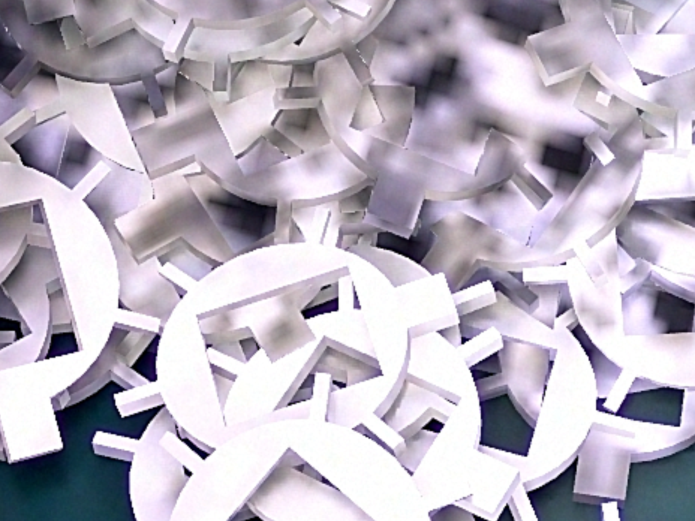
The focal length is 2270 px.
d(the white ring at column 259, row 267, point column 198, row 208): 15 millimeters
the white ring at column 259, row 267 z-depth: 343 millimeters
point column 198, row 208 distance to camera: 351 millimeters
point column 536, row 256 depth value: 345 millimeters
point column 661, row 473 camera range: 339 millimeters
